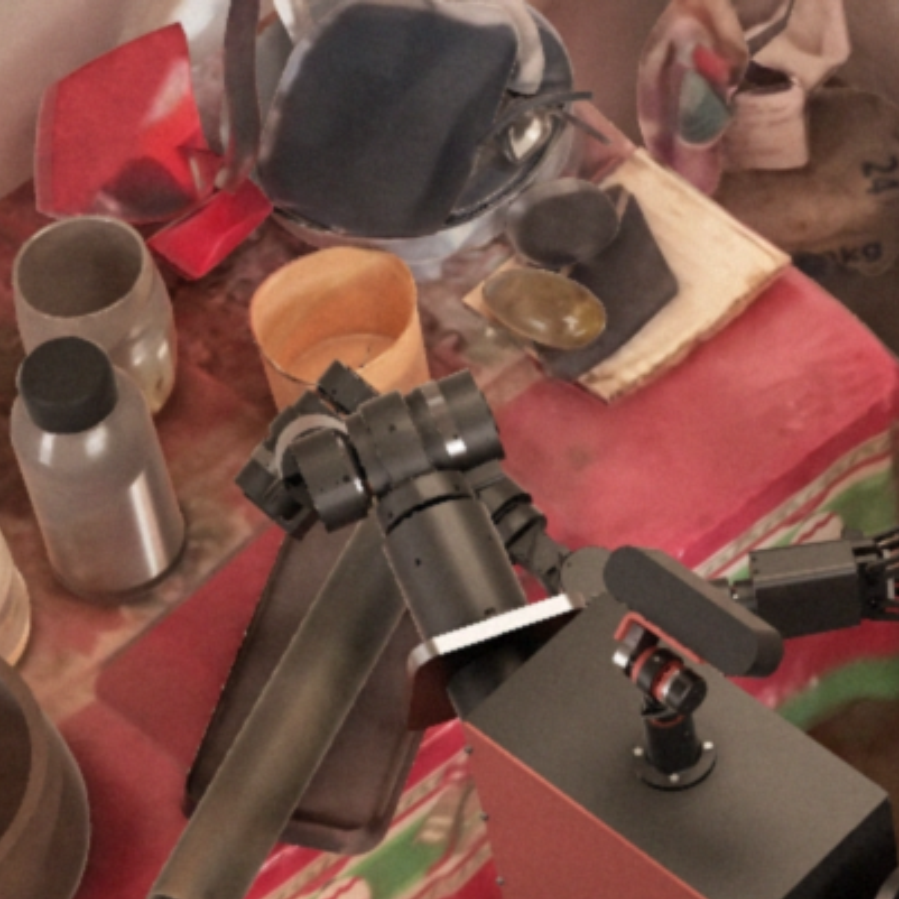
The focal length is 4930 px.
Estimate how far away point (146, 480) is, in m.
4.746
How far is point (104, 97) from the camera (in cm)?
502.0
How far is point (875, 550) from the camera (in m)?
4.410
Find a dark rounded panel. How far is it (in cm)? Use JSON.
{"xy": [380, 79], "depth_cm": 507.4}
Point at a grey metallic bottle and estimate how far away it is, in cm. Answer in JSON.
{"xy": [70, 388], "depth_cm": 464.7}
